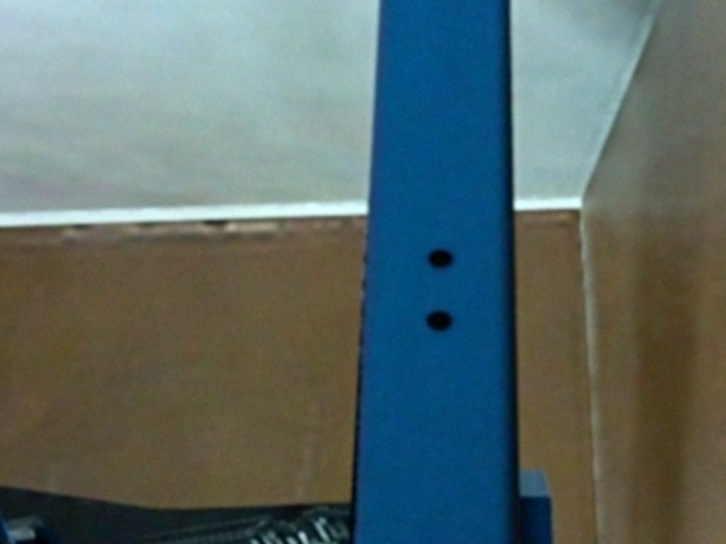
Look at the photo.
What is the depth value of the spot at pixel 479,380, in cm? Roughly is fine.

About 8 cm

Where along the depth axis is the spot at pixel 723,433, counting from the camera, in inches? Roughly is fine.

About 20 in

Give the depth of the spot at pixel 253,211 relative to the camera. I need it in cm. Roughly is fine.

About 93 cm

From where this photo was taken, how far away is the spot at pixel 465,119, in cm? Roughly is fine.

About 9 cm

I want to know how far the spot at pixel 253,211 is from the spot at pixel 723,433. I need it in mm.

About 476 mm

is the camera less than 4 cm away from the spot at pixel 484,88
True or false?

False

